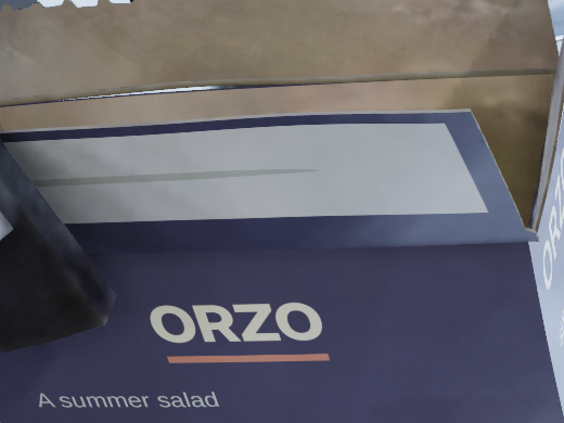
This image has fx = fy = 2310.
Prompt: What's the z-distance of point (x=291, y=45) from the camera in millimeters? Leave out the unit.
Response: 408

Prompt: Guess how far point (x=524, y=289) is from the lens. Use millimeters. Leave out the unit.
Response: 372

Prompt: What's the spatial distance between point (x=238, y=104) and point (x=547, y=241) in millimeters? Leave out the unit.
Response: 68

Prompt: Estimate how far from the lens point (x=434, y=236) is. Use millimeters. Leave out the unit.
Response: 367

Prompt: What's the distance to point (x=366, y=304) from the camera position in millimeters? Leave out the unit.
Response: 382

